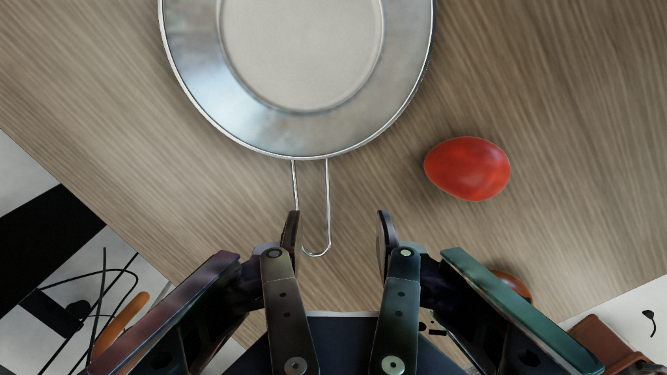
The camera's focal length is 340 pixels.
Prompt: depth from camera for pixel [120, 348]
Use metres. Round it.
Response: About 0.10 metres

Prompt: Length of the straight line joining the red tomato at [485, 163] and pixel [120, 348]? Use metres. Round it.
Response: About 0.18 metres

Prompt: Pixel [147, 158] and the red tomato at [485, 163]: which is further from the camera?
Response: Pixel [147, 158]

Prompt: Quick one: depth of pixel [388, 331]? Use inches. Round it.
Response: About 4 inches

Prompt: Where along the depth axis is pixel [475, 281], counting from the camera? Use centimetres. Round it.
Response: About 12 centimetres

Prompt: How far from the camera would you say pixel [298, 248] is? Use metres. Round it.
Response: About 0.16 metres

